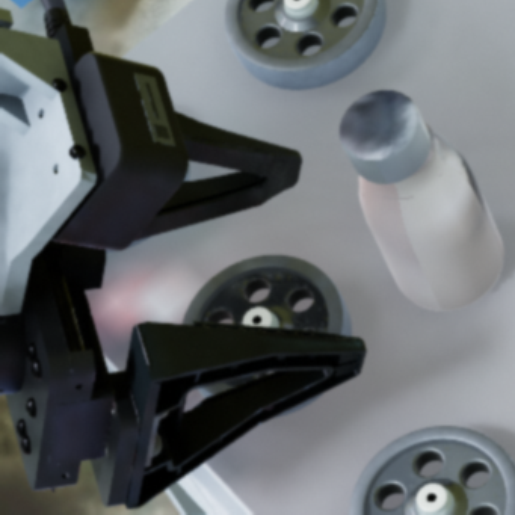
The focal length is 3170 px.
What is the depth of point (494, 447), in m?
0.97
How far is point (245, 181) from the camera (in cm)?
99.8
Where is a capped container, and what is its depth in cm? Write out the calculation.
Position in the image: (435, 181)
Endpoints: (367, 221), (474, 176)
Size in the image = sqrt((474 - 367)^2 + (221 - 176)^2) = 116 px
Physical size ≈ 3.6 cm
Depth = focal length * physical size / size in the image = 3170 * 3.6 / 116 = 98.4 cm
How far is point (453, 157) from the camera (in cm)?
97.2
